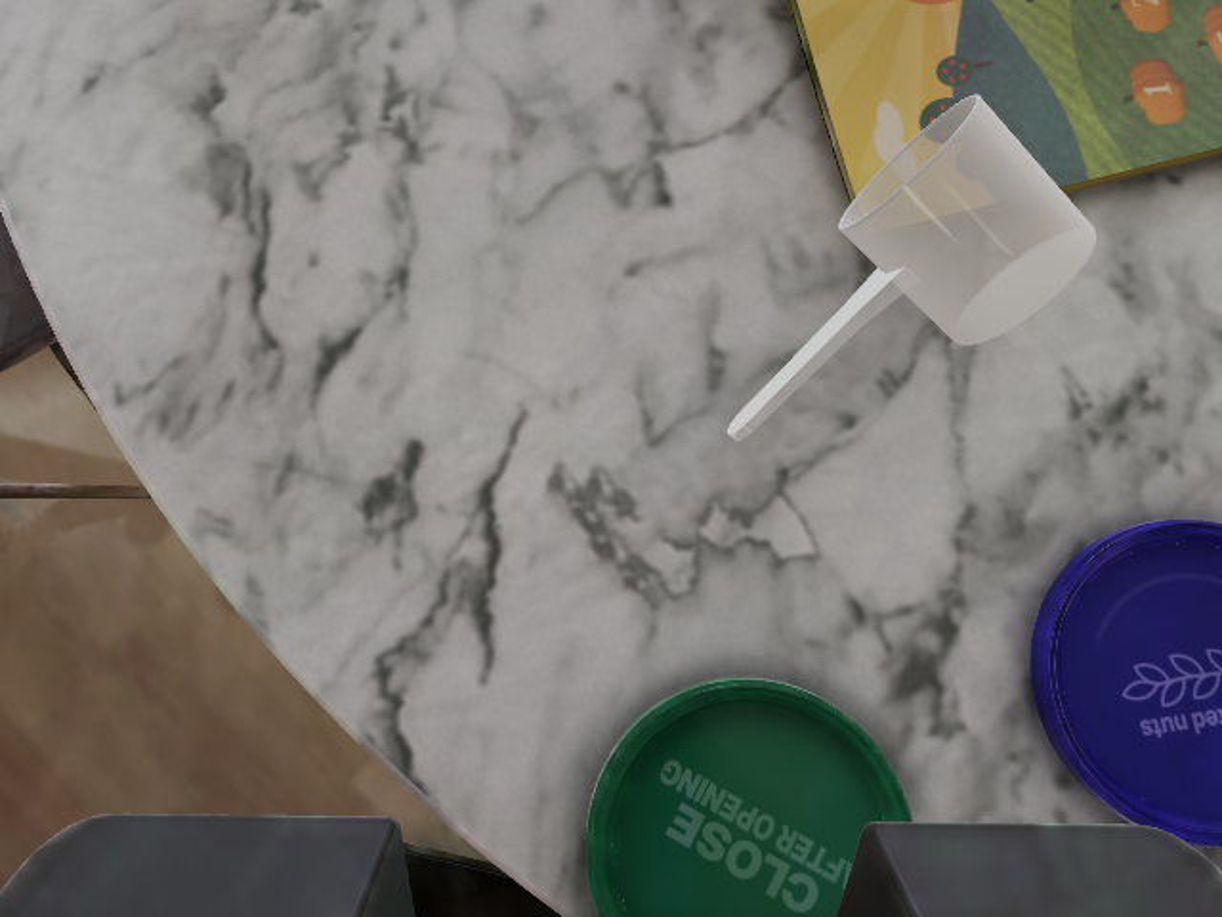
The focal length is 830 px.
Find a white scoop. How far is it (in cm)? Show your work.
Position in the image: (990, 228)
Opposite edges: (731, 435), (1040, 168)
Apparent span = √((1040 − 731)² + (435 − 168)²) = 408 px
True span ≈ 10.1 cm
Distance = focal length × true span / apparent span = 830 × 10.1 / 408 = 20.5 cm
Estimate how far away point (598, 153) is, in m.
0.26
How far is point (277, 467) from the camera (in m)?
0.25
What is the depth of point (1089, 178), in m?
0.25
